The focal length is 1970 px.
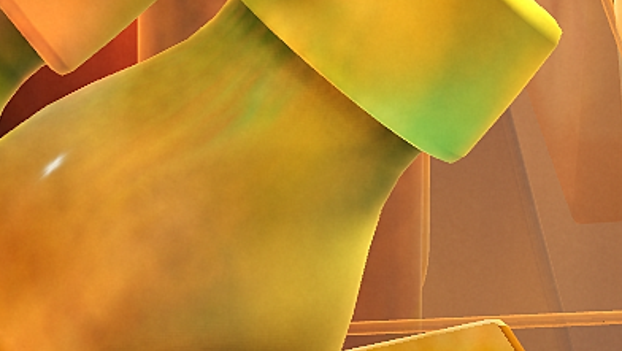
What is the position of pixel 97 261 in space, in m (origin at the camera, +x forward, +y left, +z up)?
(0.180, 0.020, -0.008)

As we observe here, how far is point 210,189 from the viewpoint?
0.182 m

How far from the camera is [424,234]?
37.2 centimetres

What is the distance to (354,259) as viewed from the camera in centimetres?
19.3

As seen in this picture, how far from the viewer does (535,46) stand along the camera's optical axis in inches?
7.34

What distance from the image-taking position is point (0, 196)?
0.186m

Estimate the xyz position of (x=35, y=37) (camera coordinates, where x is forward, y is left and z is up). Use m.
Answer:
(0.219, 0.031, 0.015)

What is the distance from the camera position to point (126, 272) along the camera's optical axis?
180 mm

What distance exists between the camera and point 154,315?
0.180 meters

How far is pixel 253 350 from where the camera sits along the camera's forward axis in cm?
18.4

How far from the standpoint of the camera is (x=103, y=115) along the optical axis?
0.188m

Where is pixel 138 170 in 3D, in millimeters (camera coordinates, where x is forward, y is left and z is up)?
(183, 16, 0)
